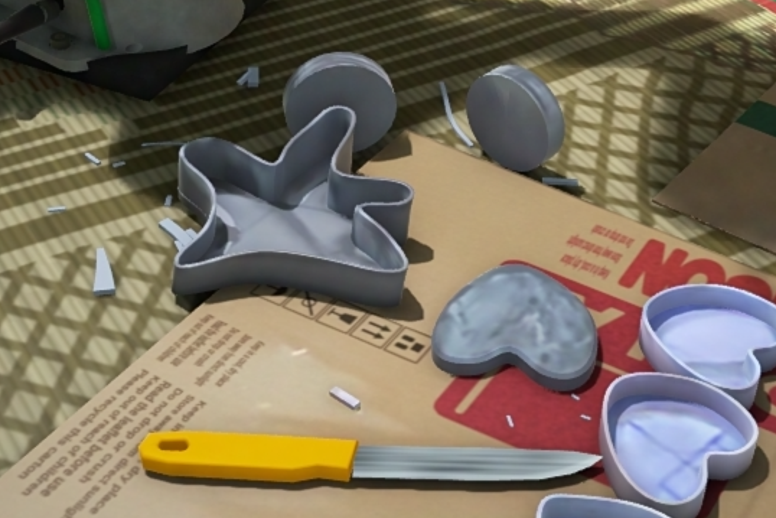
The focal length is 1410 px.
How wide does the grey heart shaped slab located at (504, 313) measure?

Approx. 8.5 centimeters.

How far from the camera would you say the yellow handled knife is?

Approx. 67.9 centimeters.

